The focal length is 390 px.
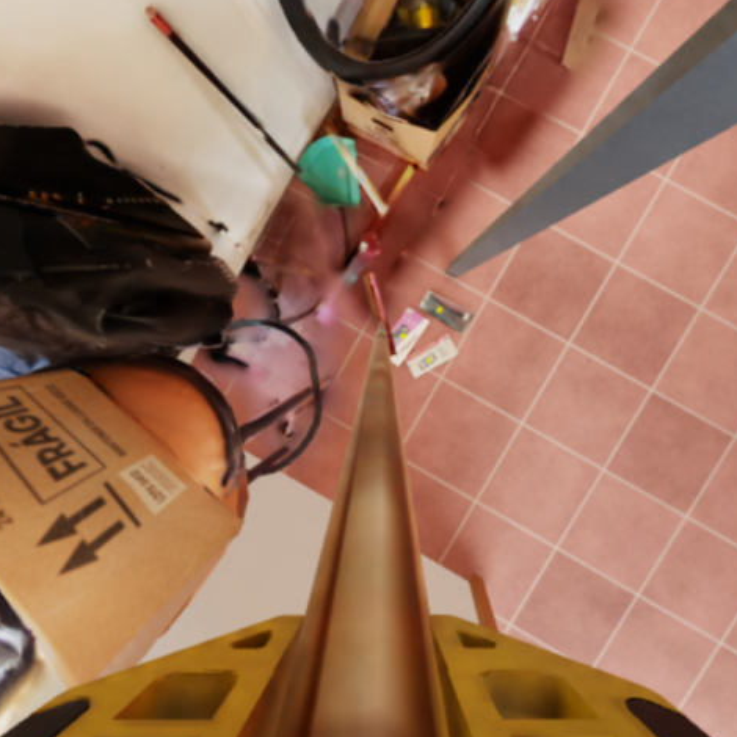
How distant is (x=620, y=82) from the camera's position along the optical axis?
3.673ft

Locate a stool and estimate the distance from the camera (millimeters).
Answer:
[203, 439], 615 millimeters

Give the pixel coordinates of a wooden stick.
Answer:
(377, 698)

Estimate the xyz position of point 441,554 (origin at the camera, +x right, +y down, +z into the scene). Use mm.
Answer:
(256, 612, 1436)

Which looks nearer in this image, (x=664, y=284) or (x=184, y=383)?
(x=184, y=383)

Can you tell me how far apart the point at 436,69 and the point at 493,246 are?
0.688 meters

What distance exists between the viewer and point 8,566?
352 millimetres

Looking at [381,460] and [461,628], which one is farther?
[381,460]

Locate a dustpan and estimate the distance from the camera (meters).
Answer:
[339,184], 1.210 meters

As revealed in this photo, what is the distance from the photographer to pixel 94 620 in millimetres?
379

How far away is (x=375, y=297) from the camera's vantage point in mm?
1198

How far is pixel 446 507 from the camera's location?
4.615 ft

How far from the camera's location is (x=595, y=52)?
1.110 m

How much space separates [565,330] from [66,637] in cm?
133.2

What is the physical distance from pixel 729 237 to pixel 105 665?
1.749 m

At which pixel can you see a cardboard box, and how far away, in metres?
(69, 504), 0.410 metres

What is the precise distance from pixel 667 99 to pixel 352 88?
1.029 m

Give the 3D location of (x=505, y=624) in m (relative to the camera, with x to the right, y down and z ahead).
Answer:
(0.475, 0.849, 1.457)

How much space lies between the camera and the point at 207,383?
2.045ft

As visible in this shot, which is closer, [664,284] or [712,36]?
[712,36]

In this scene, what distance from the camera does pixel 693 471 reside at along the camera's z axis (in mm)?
1314
